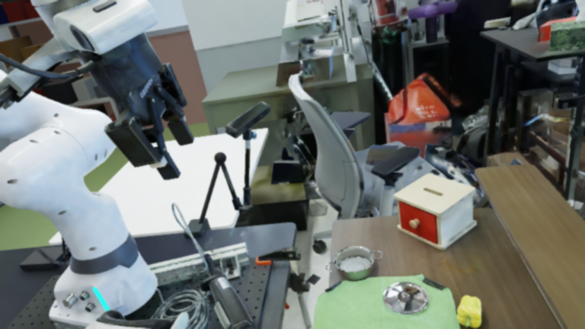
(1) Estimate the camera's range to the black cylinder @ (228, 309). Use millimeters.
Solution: approximately 798 millimeters
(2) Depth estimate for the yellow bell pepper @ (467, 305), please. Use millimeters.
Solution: approximately 814 millimeters
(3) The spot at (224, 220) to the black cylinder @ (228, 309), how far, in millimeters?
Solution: approximately 530 millimeters
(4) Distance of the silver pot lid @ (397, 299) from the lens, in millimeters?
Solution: approximately 904 millimeters
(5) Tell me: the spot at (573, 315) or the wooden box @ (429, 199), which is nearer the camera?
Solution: the spot at (573, 315)
